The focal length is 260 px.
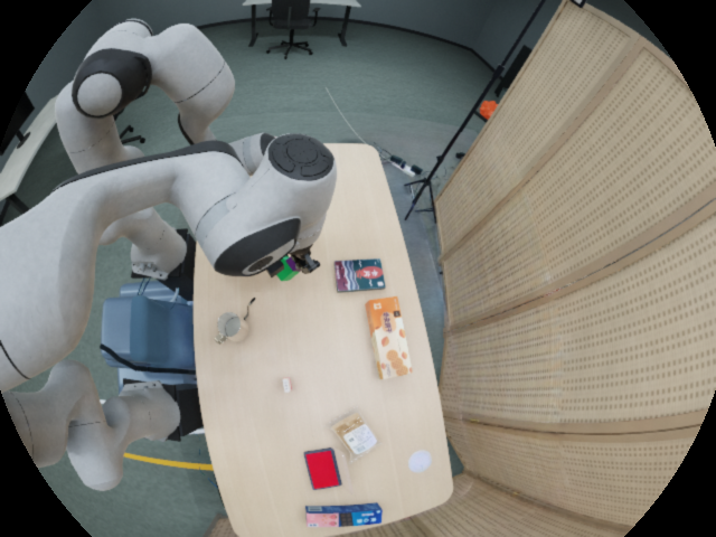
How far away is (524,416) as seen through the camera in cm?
70.8

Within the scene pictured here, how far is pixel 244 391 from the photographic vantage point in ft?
1.997

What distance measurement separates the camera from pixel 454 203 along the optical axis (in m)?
1.571

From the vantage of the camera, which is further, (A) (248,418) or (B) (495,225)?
(B) (495,225)

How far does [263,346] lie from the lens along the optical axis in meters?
0.667

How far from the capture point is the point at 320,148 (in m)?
0.248

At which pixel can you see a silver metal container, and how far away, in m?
(233, 331), 0.662 m

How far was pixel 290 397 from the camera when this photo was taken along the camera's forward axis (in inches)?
24.76

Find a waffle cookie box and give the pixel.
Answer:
(392, 321)

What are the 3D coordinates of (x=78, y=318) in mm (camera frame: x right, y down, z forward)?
(-192, 34, 102)

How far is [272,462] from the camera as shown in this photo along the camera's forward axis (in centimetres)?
54.5

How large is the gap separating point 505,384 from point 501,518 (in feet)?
2.184

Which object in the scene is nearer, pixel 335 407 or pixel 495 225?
pixel 335 407

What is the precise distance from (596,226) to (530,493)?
1162mm

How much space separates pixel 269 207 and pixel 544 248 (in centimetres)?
99.0

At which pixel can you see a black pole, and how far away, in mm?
(460,130), 1172 mm

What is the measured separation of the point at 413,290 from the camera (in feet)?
2.683

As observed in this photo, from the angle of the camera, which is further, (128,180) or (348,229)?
(348,229)

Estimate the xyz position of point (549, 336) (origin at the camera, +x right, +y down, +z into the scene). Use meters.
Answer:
(0.679, 0.240, 0.726)

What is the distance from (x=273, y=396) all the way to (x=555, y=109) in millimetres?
1408

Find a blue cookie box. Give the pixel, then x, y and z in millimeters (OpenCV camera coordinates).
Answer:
(365,510), at (20, 665, 496)
